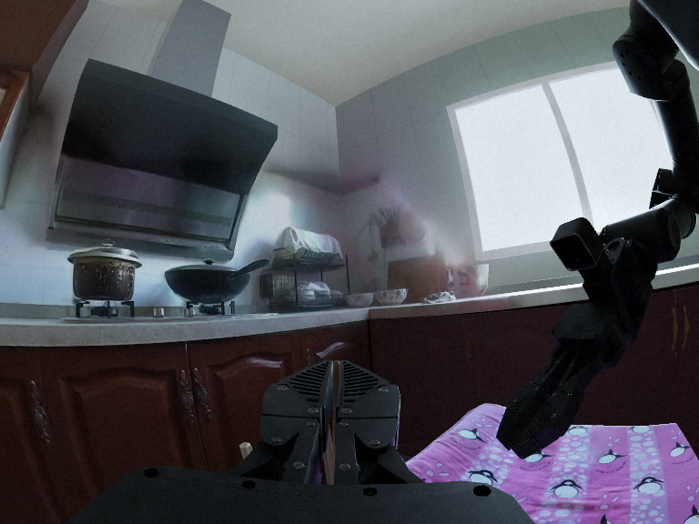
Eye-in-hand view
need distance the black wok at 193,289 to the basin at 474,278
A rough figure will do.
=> 126 cm
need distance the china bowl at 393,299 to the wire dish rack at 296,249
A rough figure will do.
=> 57 cm
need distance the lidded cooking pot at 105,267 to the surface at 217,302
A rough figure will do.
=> 46 cm
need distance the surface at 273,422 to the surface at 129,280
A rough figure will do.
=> 95 cm
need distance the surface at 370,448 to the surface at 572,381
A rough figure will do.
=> 26 cm
